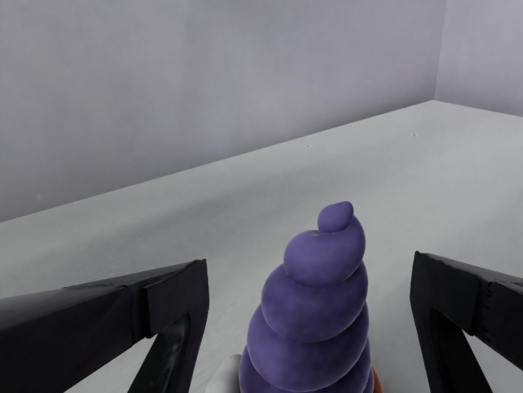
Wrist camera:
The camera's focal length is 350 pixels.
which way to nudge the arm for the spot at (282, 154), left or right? left
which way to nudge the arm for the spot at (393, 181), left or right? right
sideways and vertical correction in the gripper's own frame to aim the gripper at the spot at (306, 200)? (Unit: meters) left: 0.005 m, then down: 0.045 m
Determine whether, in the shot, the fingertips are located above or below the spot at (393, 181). below
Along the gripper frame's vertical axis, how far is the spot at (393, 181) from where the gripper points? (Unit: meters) down: 0.038 m
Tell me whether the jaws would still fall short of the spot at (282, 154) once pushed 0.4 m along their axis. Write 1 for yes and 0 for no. 0
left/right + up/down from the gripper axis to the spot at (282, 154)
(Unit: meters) left: 0.033 m, then down: 0.025 m
